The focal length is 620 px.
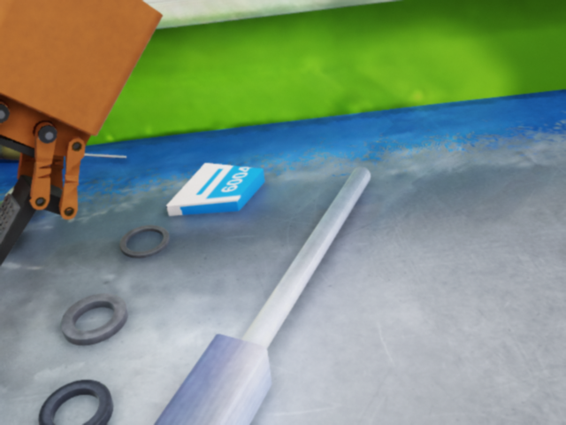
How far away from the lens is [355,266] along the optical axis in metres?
0.447

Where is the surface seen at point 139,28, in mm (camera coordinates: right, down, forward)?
(-81, -103, 349)

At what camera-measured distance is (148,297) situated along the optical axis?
438 millimetres

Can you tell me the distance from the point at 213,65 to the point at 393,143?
0.191m

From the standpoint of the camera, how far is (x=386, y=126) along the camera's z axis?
621 mm

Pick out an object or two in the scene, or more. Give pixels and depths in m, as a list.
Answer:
- thick dark grey ring (50,403): 0.359 m

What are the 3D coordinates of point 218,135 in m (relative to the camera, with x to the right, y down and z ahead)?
(-0.066, -0.078, 0.634)

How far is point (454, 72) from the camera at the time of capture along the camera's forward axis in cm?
63.5

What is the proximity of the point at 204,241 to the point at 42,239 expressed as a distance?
5.39 inches

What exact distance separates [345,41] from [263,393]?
378 millimetres

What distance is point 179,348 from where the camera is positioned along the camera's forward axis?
0.395 m

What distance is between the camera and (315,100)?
0.638 meters

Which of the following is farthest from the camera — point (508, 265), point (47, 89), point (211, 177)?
point (211, 177)

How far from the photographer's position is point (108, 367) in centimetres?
38.7

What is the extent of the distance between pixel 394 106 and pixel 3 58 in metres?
0.427

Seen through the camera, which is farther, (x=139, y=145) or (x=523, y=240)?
(x=139, y=145)

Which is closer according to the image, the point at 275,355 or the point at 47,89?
the point at 47,89

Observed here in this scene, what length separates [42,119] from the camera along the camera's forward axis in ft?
1.139
